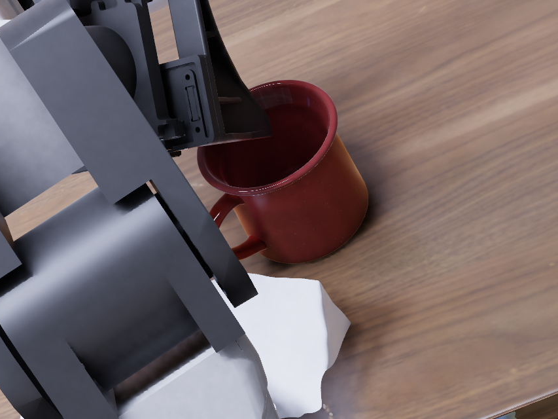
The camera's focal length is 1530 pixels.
Operator: Compute the depth of the spot at pixel (181,167) in camera coordinates. Use cm.
Robot: That's 107 cm.
Operator: How far does the spot at pixel (218,188) lie from the point of view of this shot? Use cm.
Robot: 92 cm.
Operator: The spot at pixel (174,300): more than 23 cm from the lens or not? Return a boolean.
Robot: true
